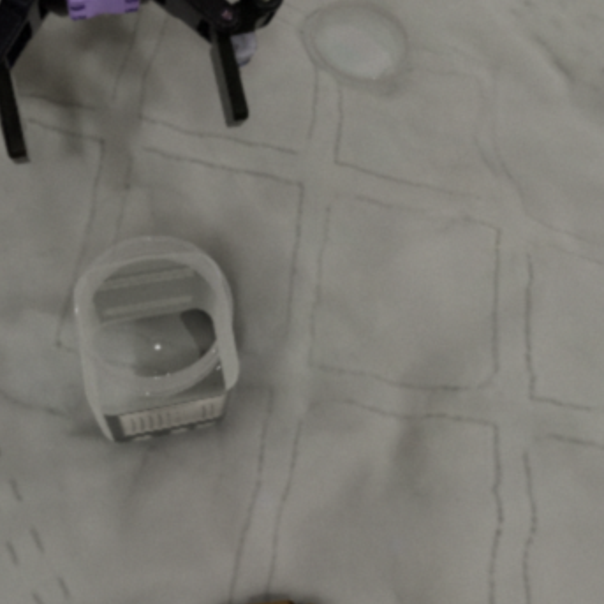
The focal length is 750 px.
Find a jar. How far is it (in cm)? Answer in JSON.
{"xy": [157, 286], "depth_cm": 37.3}
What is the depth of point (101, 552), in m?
0.34
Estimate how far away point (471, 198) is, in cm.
44.3
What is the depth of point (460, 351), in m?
0.40
